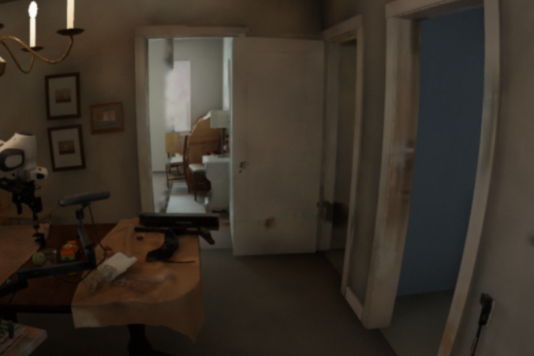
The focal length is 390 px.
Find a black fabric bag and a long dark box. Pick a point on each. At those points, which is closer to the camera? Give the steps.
Black fabric bag: at (157, 253), depth: about 172.0 cm
Long dark box: at (181, 219), depth: about 217.3 cm
Depths: 172.0 < 217.3
Answer: black fabric bag
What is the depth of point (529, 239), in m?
1.06
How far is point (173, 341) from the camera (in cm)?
238.1
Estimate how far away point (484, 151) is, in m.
1.27
